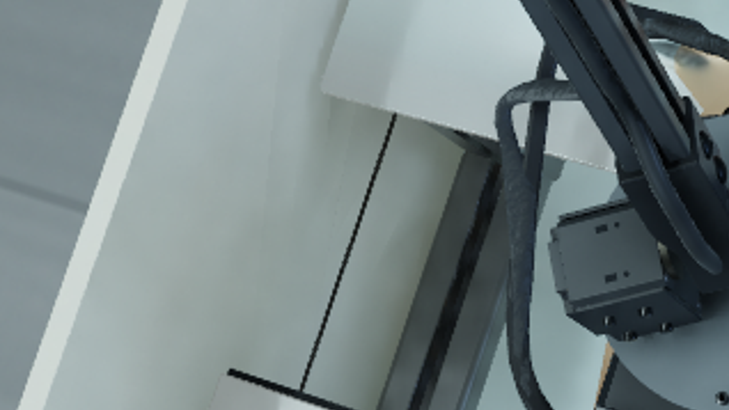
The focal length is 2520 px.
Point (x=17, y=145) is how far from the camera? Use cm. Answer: 216.7
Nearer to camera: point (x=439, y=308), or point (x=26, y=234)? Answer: point (x=439, y=308)
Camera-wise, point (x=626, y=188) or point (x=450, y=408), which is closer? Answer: point (x=626, y=188)
